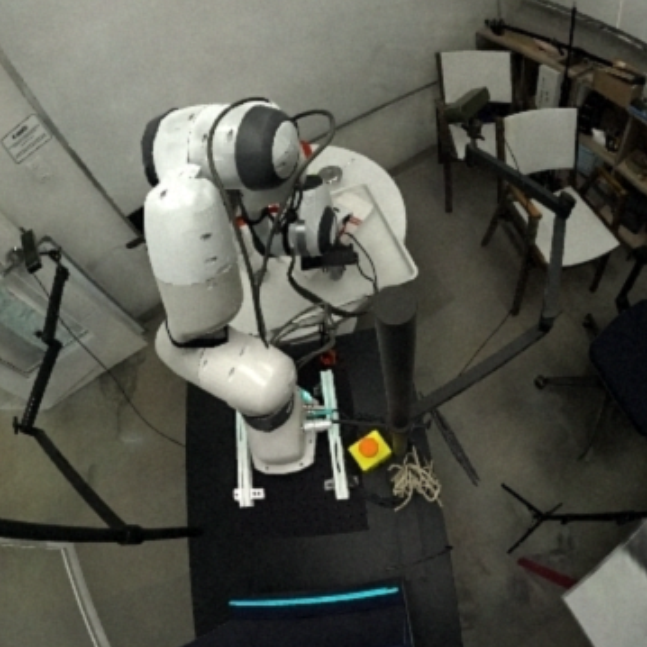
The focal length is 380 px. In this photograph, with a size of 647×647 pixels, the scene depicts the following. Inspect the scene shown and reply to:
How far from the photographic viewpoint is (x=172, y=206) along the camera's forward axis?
362mm

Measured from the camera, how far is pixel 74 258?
5.015 ft

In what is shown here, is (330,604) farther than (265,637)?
Yes

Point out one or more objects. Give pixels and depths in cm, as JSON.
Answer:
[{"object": "laptop", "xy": [366, 637], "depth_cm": 42.0}, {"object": "emergency stop box", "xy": [370, 455], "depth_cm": 72.7}, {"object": "office chair", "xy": [629, 343], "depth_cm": 114.8}]

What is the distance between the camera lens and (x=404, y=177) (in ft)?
7.422

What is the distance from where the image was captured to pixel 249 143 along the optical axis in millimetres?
359

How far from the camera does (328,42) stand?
53.22 inches

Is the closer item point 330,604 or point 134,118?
point 330,604

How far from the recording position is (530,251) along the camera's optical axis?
53.56 inches

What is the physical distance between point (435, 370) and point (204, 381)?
53.10 inches

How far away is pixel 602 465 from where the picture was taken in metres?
1.305

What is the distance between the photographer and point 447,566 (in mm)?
685

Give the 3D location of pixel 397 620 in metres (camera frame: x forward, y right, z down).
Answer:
(0.468, 0.126, 0.472)

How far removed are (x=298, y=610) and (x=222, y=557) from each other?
0.273m

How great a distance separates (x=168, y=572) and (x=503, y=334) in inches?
77.40

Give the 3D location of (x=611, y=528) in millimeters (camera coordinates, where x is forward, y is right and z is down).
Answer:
(1167, 1269, 933)

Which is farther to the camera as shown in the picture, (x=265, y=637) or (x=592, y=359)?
(x=592, y=359)

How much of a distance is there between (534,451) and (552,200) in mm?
1269
